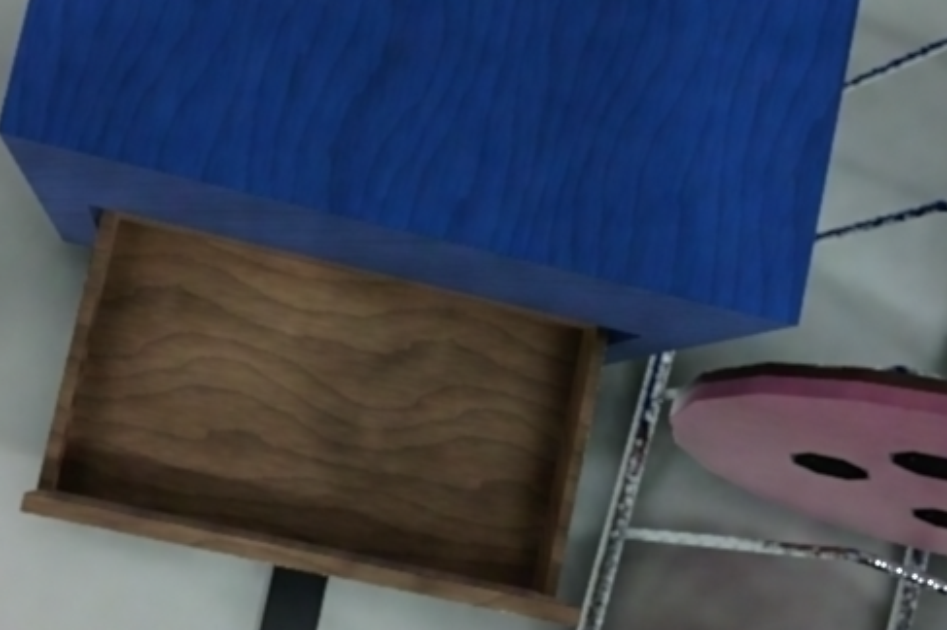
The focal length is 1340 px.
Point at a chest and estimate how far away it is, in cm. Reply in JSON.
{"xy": [481, 166], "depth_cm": 22.8}
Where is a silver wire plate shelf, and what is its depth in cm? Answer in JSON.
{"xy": [621, 520], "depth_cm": 34.2}
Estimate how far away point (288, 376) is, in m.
0.304
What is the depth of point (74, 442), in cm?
29.7
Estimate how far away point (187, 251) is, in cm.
30.3
